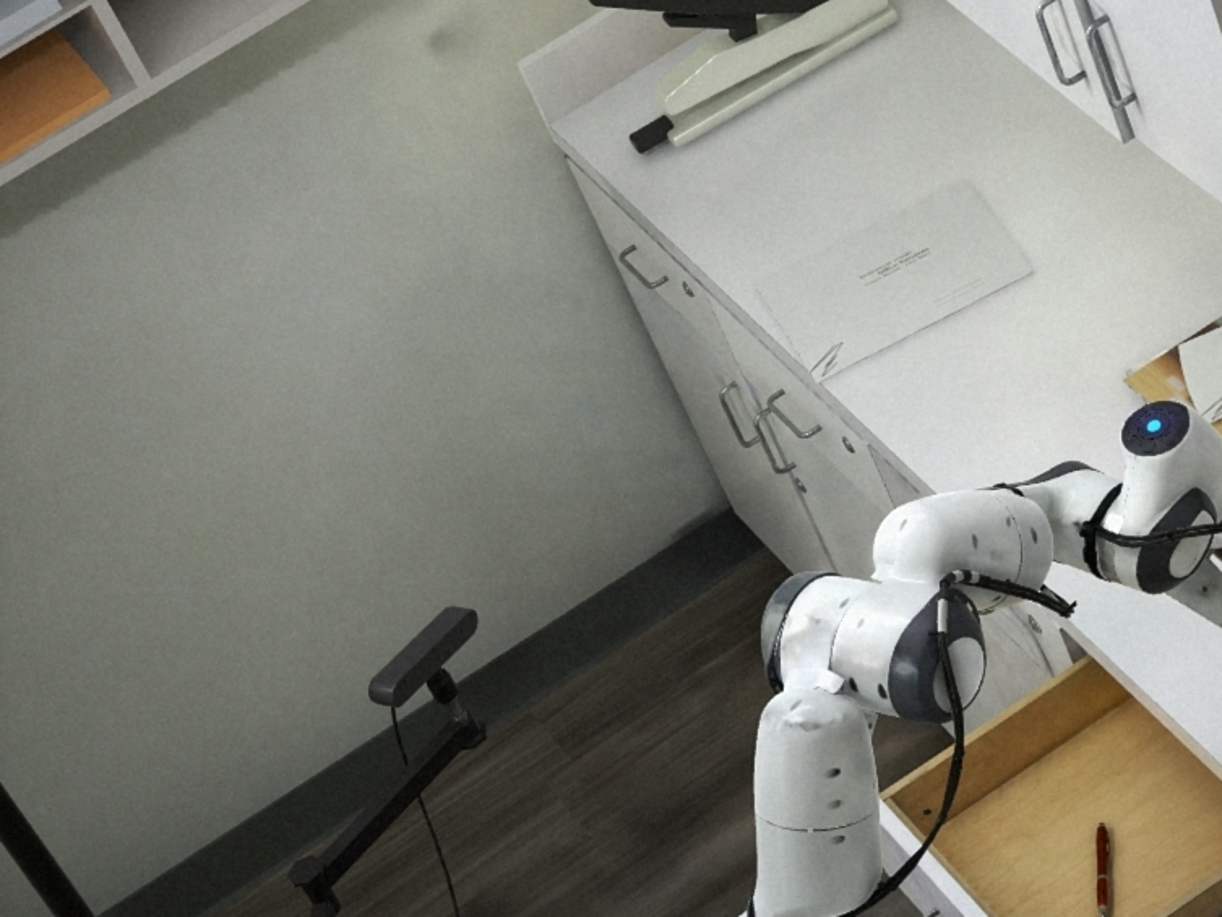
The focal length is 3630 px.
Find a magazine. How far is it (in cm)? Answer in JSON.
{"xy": [1143, 382], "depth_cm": 417.5}
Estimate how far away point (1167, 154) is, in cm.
369.3
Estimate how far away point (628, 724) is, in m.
5.390
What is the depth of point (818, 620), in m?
3.199
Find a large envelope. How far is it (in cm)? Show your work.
Pixel: (833, 292)
Edge pixels: (785, 334), (999, 225)
Span in pixels = √((999 - 785)² + (334 - 225)²) = 240 px
Physical span ≈ 30.0 cm
Depth = focal length · physical span / span in pixels = 3630 · 30.0 / 240 = 453.8 cm
